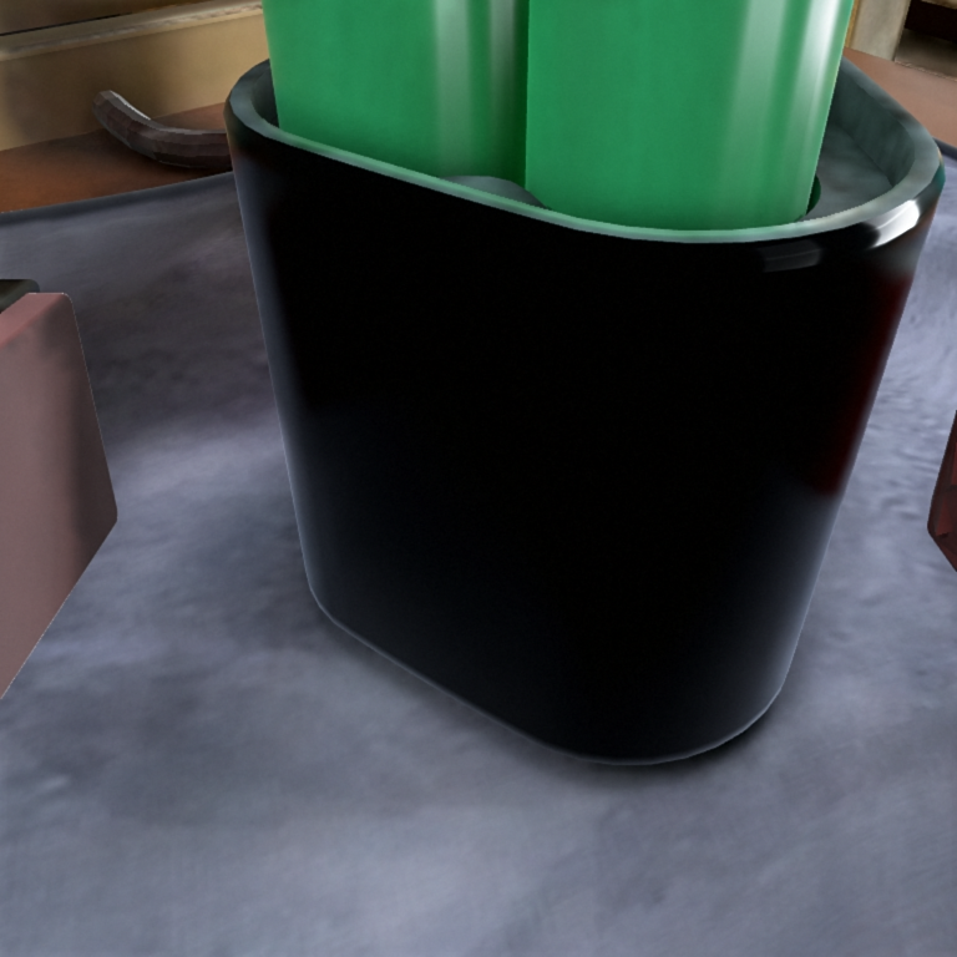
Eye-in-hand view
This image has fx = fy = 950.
<question>Relative to the hand, does the point at (77, 606) fall on the left or right?
A. left B. right</question>
<answer>A. left</answer>
<question>In this picture, how far from the camera is the point at (152, 16)?
A. 0.557 m B. 0.347 m C. 0.216 m D. 0.893 m</question>
<answer>C. 0.216 m</answer>
<question>With depth held fixed, what translation aligns the gripper with the point at (862, 567)?
A. left: 0.037 m, down: 0.023 m B. right: 0.037 m, up: 0.023 m C. right: 0.037 m, down: 0.023 m D. left: 0.037 m, up: 0.023 m</question>
<answer>C. right: 0.037 m, down: 0.023 m</answer>
<question>how far is the point at (77, 606) off the gripper line vertically in the hand cam
A. down: 0.025 m B. up: 0.025 m</question>
<answer>A. down: 0.025 m</answer>
<question>Exercise: find the lateral displacement from the fingertips to the point at (152, 16).
A. right: 0.080 m B. left: 0.080 m</question>
<answer>B. left: 0.080 m</answer>
